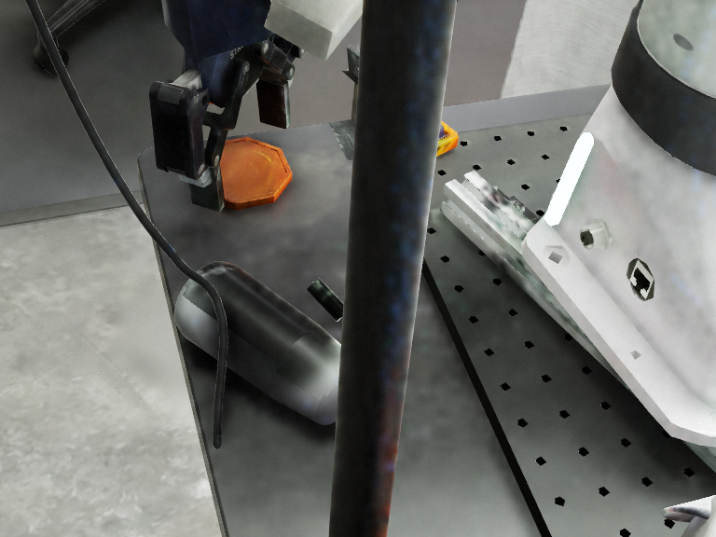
[request] What's the 3D distance the spot at pixel [345, 80] to the spot at pixel [663, 129]?
[reply] ~168.8cm
[request] Which one is closer to the lens, the spot at pixel [552, 52] or the spot at pixel [677, 188], in this image?
[reply] The spot at pixel [677, 188]
[request] Which is closest to the camera between the spot at pixel [714, 130] and the spot at pixel [345, 80]?
[reply] The spot at pixel [714, 130]
